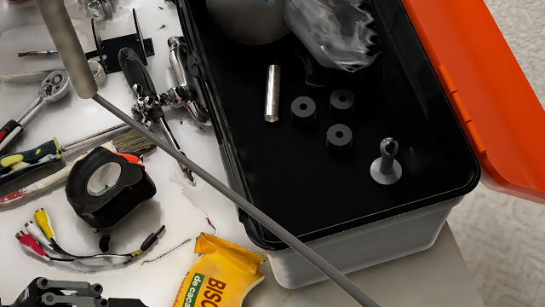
| depth to the ratchet wrench at (59, 83) (cm) | 95.3 |
| the yellow cookie packet at (207, 280) depth (cm) | 82.5 |
| the black tape measure at (94, 197) distance from lens (cm) | 85.4 |
| the av cable at (44, 222) depth (from camera) (cm) | 88.1 |
| depth order pixel (29, 65) vs pixel (424, 31) - farther | pixel (29, 65) |
| farther from viewpoint pixel (464, 212) vs pixel (505, 60) | pixel (464, 212) |
| camera depth of the silver metal tube at (274, 78) (cm) | 94.7 |
| lens-to-pixel (290, 180) distance (cm) | 90.2 |
